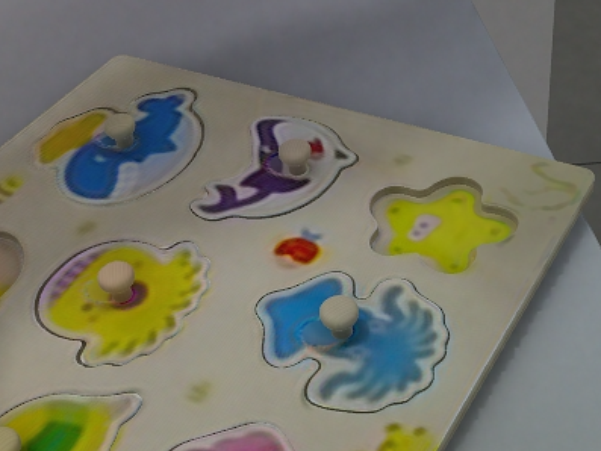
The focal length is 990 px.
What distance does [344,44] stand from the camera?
0.445 m

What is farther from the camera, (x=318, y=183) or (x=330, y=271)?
(x=318, y=183)

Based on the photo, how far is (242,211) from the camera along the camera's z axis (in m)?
0.351

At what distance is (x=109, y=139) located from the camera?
394mm

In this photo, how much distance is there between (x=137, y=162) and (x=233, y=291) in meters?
0.085

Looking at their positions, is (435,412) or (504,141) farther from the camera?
(504,141)

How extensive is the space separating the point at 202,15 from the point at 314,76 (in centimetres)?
8.3

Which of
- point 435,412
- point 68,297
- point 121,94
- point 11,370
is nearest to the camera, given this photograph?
point 435,412

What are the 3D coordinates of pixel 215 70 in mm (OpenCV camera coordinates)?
(-38, -69, 440)

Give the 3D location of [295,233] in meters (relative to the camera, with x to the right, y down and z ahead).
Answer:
(-0.002, 0.003, 0.338)

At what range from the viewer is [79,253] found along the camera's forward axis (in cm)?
34.7

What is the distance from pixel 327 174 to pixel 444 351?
0.311 ft

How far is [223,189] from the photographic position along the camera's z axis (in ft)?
1.185

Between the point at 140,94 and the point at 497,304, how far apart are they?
7.42 inches

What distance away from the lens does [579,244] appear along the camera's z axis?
0.330m

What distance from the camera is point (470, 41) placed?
0.435 metres

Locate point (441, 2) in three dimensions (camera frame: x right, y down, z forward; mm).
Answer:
(67, -106, 464)

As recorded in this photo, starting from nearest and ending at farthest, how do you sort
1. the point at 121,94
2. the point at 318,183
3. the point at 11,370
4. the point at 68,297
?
1. the point at 11,370
2. the point at 68,297
3. the point at 318,183
4. the point at 121,94

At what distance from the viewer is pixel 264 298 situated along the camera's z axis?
0.317m

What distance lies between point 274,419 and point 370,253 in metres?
0.071

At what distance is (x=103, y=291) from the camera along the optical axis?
0.330 meters

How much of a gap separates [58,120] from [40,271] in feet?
0.298

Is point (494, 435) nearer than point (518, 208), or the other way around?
point (494, 435)
